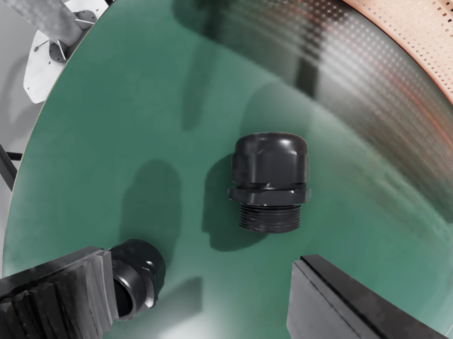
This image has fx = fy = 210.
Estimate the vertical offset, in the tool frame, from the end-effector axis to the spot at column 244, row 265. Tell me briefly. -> It's 1.6 cm down in the gripper's frame.
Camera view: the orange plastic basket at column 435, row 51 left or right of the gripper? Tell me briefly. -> Pretty sure it's right.
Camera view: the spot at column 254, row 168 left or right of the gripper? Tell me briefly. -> Pretty sure it's right.
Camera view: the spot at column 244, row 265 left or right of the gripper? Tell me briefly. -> Pretty sure it's right.
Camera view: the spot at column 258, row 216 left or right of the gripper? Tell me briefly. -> Pretty sure it's right.
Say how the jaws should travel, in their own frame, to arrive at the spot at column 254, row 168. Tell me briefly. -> Shift 2.2 cm right, 4.4 cm up and 2.9 cm forward.
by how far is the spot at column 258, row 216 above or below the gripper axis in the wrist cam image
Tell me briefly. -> Should be 2.2 cm up.
